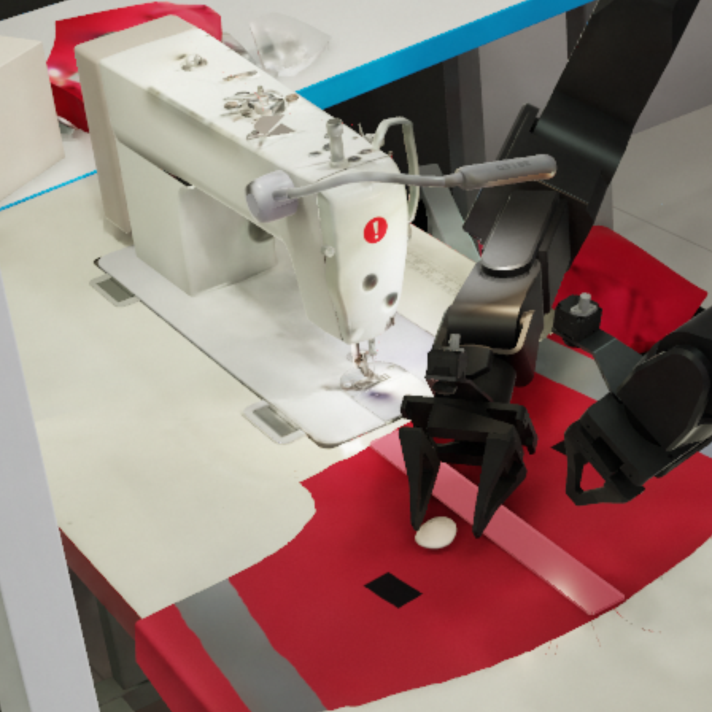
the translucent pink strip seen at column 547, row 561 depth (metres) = 1.47
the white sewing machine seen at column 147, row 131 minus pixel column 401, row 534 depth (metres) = 0.32
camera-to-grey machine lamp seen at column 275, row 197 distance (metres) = 1.60
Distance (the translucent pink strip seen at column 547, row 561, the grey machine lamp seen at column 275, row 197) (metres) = 0.39
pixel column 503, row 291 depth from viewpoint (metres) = 1.57
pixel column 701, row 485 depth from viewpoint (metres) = 1.54
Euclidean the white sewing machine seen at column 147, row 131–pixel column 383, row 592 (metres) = 0.60
